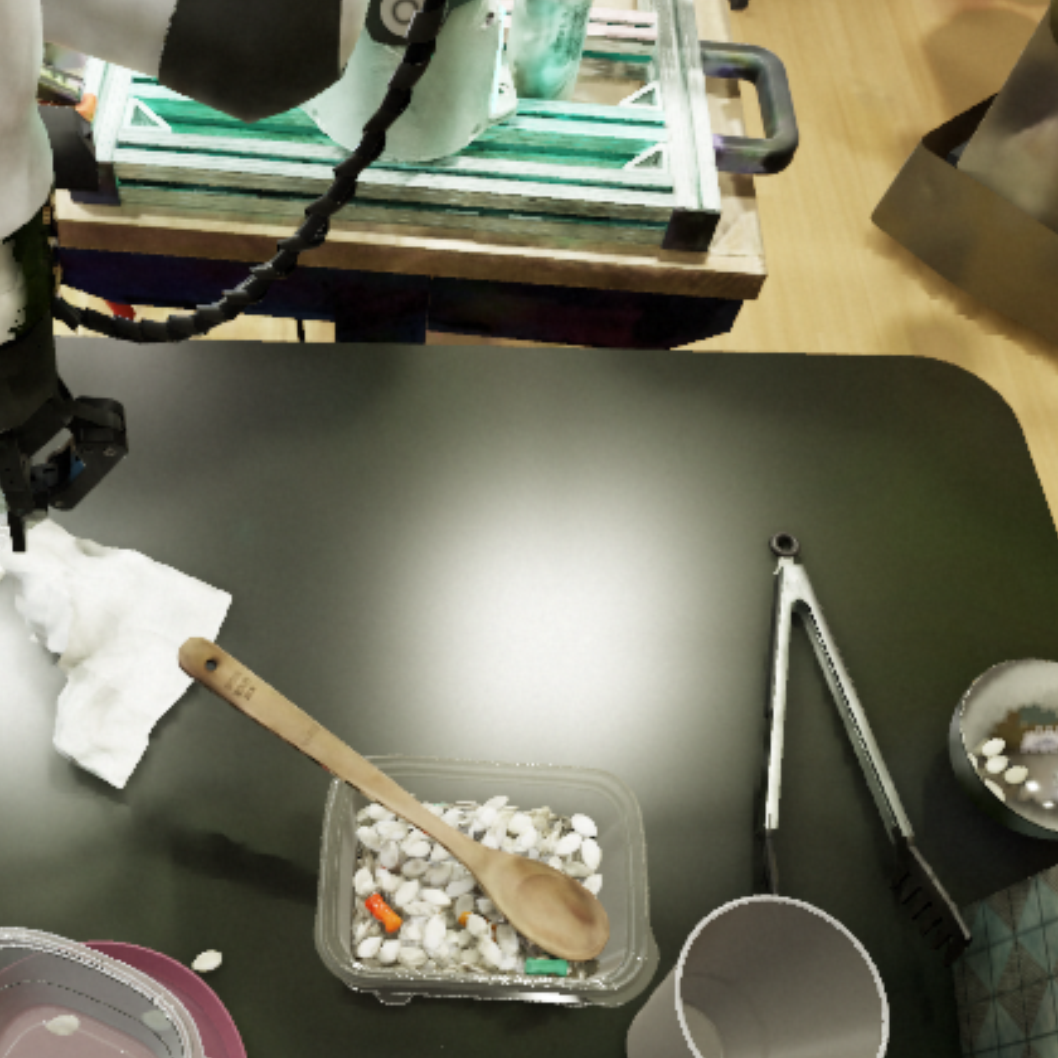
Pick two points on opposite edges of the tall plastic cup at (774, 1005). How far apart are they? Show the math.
True size ≈ 11.0 cm
Opposite edges: (655, 990), (888, 1020)
Size in pixels = √((888 - 655)² + (1020 - 990)²) = 235 px
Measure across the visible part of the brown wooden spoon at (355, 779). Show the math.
True size ≈ 29.9 cm
Opposite edges: (176, 660), (604, 945)
Size in pixels = √((604 - 176)² + (945 - 660)²) = 514 px
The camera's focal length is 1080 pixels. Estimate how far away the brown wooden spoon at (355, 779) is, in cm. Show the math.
Distance from the camera = focal length × true size / size in pixels = 1080 × 29.9 / 514 = 62.8 cm
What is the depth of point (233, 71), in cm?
35.3
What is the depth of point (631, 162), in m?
0.851
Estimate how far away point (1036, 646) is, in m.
0.785
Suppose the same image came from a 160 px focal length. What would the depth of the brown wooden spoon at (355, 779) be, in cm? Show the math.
Distance from the camera = focal length × true size / size in pixels = 160 × 29.9 / 514 = 9.3 cm
